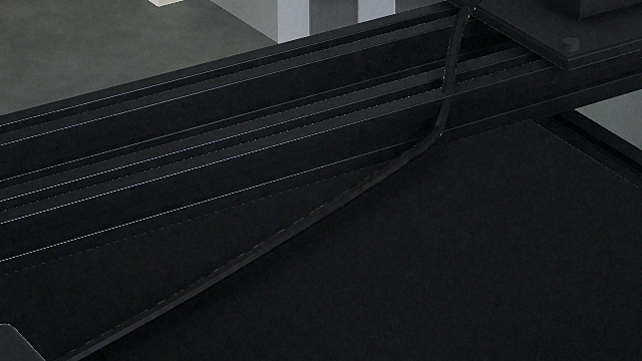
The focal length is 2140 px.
the black cable at column 421, row 146 depth from viewpoint ... 1072 millimeters.
depth of the spot at pixel column 577, row 74 ... 1140 millimeters.
closer to camera (the spot at pixel column 417, row 97 vs the spot at pixel column 557, row 324) ... The spot at pixel column 557, row 324.
lens-to-spot at pixel column 191, row 183 distance ... 1029 millimeters.
the spot at pixel column 118, row 245 distance from lens ... 1009 millimeters.
camera depth of the spot at pixel column 502, row 254 ... 1002 millimeters.
